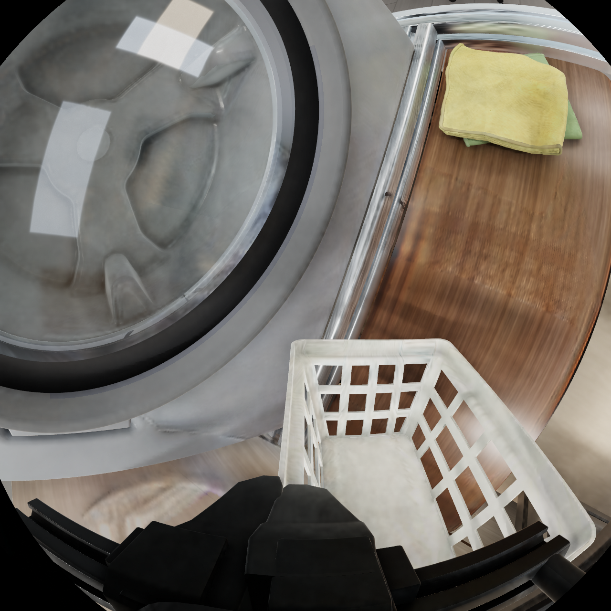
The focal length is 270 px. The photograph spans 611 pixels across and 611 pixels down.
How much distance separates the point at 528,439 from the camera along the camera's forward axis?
7.1 cm

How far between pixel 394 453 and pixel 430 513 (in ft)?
0.159

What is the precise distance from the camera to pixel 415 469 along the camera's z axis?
0.129m

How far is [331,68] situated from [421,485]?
221 mm

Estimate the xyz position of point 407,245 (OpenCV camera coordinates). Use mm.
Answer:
(82, -48, 200)

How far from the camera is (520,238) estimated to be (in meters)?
0.139

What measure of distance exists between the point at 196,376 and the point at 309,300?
0.304 ft

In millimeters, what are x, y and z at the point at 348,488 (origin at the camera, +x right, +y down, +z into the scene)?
(23, 99, 121)

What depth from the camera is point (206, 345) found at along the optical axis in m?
0.112

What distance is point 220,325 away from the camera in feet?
0.382

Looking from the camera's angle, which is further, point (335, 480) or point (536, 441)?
point (536, 441)

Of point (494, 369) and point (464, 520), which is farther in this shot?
point (494, 369)

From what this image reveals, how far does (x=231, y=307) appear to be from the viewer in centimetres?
12.9

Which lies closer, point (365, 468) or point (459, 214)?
point (365, 468)

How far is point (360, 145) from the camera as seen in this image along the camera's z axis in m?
0.152

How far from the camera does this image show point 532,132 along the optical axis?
108 millimetres

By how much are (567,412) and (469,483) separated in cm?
16.8
